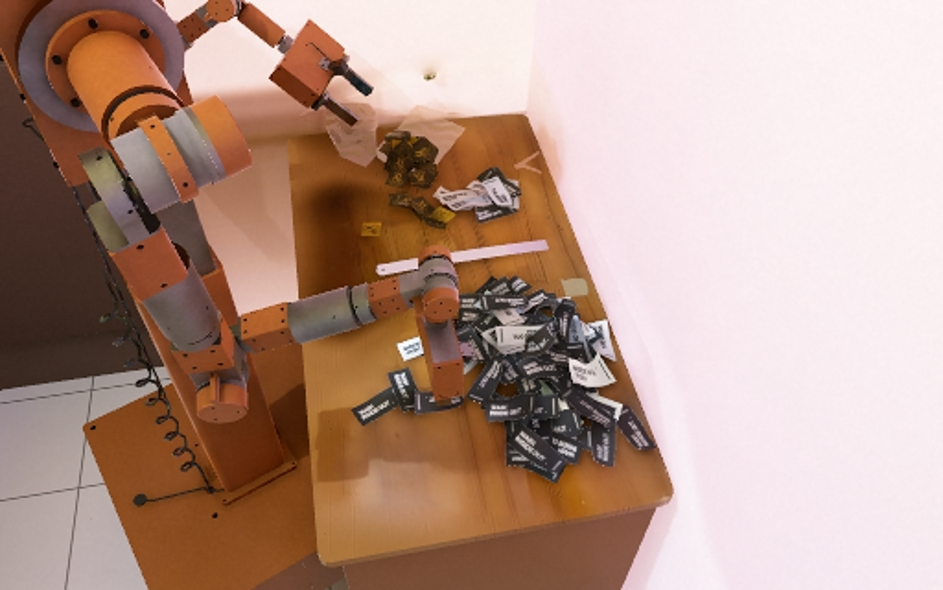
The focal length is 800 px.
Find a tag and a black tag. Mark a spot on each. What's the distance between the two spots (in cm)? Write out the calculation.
Tag: pixel (503, 336), depth ≈ 137.0 cm
Black tag: pixel (380, 408), depth ≈ 131.0 cm
Gap across the image ≈ 23.6 cm
Depth gap = 137.0 − 131.0 = 6.0 cm
Distance = √(gap across the image² + depth gap²) = √(23.6² + 6.0²) = 24.4 cm
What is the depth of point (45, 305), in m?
1.979
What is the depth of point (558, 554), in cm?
136.1
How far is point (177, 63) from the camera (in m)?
0.891
